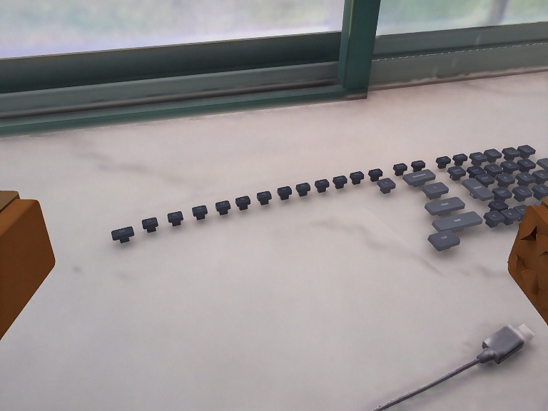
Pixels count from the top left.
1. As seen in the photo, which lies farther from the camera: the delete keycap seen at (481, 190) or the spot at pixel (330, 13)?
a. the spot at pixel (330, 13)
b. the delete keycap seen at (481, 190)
a
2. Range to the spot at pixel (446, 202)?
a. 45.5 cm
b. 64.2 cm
a
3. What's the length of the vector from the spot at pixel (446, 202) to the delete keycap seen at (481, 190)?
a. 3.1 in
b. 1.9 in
b
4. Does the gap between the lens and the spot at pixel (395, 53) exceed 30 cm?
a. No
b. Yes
b
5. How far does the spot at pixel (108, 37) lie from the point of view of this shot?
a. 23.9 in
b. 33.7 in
a
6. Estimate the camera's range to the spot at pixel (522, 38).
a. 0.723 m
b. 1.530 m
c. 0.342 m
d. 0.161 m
a
